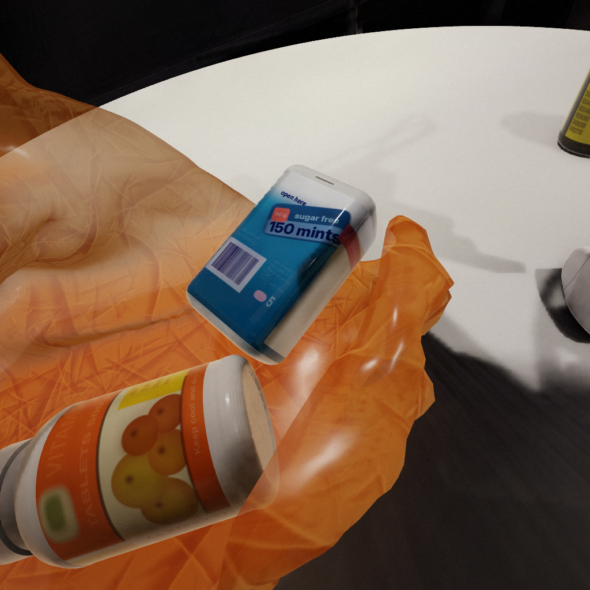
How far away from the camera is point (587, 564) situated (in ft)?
0.331

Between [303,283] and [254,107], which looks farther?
[254,107]

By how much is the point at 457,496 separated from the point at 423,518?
0.016m

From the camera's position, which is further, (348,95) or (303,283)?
(348,95)

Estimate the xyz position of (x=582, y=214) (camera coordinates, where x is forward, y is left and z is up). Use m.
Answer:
(0.197, -0.183, 0.051)

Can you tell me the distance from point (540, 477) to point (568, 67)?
0.430 m

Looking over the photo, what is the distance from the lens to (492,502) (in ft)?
0.377

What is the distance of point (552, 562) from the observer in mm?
103

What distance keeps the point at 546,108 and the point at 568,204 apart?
148 mm

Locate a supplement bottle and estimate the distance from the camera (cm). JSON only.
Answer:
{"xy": [180, 465], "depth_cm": 9.2}

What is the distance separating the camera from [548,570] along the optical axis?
0.102 m

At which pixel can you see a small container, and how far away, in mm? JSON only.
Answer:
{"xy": [266, 294], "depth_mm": 138}

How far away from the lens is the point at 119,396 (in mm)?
111

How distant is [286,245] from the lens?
0.475 feet

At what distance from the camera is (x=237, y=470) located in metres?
0.092

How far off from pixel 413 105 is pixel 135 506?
0.404 m

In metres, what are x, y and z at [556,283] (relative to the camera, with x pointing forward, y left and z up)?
(0.168, -0.142, 0.006)

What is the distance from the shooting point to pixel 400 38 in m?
0.502

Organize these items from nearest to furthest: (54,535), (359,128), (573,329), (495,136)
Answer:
(54,535) < (573,329) < (495,136) < (359,128)
